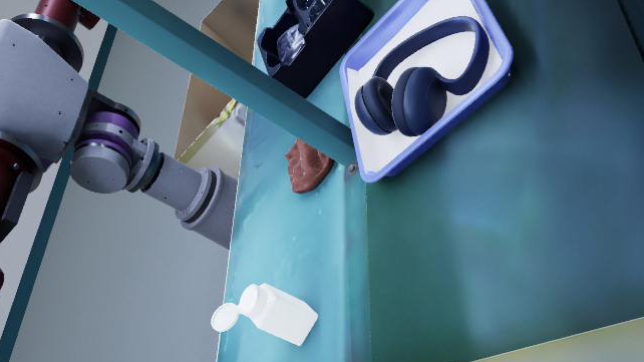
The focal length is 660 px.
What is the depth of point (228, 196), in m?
1.48
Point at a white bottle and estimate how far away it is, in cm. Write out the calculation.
Position in the image: (272, 318)
Edge pixels: (223, 304), (315, 320)
Apparent size = sqrt((315 - 223)**2 + (320 - 304)**2) = 93 px
True size ~ 13.3 cm
Distance = focal length * true size / apparent size = 660 * 13.3 / 93 = 94.4 cm
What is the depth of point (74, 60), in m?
1.44
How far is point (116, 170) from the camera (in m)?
1.35
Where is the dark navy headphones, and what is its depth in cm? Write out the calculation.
Position in the image: (419, 98)
Edge pixels: (368, 129), (480, 24)
Apparent size = sqrt((480 - 368)**2 + (129 - 24)**2) = 154 px
True size ~ 20.0 cm
Distance = focal length * true size / apparent size = 660 * 20.0 / 154 = 85.7 cm
